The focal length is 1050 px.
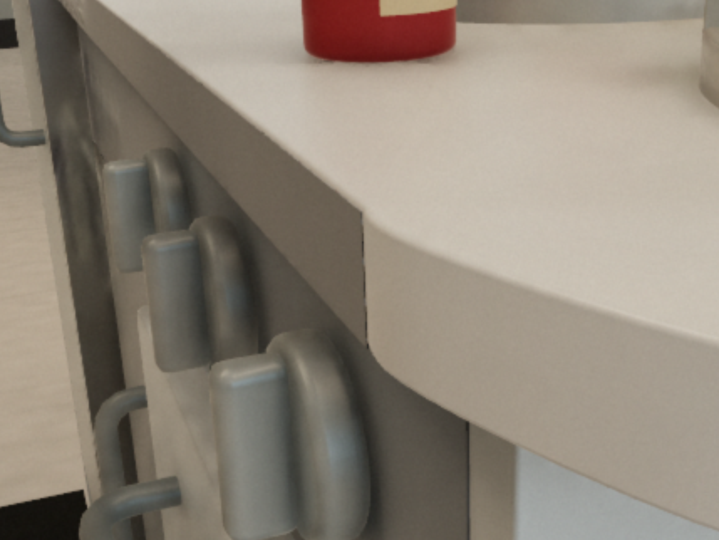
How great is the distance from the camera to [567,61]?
197 mm

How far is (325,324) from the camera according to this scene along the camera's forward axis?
0.18 metres

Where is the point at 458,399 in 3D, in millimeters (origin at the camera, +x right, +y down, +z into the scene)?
(10, 13, 104)

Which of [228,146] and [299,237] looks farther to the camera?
[228,146]

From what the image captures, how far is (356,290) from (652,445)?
45 mm

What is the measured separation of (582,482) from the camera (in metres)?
0.12

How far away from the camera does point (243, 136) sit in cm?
16.6

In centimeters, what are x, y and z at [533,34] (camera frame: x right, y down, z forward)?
(3.8, -5.2, 23.1)

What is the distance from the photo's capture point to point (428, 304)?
10.4 cm

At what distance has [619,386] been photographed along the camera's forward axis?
0.09 m

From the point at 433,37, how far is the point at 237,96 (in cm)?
4.6

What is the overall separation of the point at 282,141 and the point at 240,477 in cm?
5.9

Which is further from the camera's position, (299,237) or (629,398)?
(299,237)

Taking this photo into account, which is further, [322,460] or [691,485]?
[322,460]

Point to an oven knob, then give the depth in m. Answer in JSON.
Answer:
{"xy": [196, 280], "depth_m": 0.236}

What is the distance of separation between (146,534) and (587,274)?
1.976ft

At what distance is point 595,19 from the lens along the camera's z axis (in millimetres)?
242

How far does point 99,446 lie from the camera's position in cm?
40.9
